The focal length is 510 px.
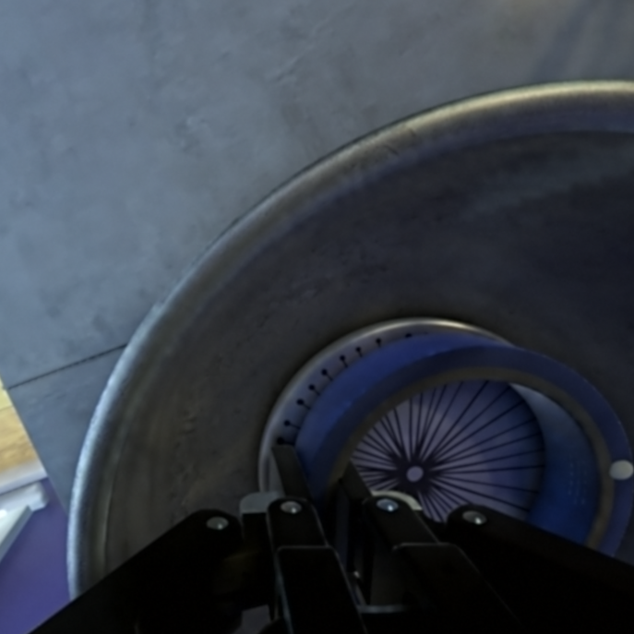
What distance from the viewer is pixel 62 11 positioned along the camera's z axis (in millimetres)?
146

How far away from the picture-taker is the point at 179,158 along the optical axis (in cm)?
15.9

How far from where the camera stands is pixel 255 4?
0.158 metres

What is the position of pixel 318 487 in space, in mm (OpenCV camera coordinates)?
(-1, 49, 141)

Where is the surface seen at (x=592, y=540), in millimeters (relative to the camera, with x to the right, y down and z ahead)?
(77, 66, 159)

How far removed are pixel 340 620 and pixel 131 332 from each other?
11.8cm

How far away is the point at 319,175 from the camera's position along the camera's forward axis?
9.3 centimetres

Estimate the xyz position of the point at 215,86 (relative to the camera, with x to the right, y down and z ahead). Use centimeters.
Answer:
(-3.3, -6.9, 15.9)

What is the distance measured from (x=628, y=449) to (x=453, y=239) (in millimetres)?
76

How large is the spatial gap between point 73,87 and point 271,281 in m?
0.087

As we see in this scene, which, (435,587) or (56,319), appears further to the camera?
(56,319)

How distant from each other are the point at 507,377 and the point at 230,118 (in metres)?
0.111

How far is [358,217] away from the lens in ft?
0.431

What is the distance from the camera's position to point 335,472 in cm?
14.1

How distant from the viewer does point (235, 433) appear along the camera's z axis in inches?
6.44

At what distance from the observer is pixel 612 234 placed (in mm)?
151

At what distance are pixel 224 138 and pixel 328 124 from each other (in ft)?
0.106

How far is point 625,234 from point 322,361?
84 millimetres

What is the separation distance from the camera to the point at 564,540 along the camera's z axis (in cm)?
11.4
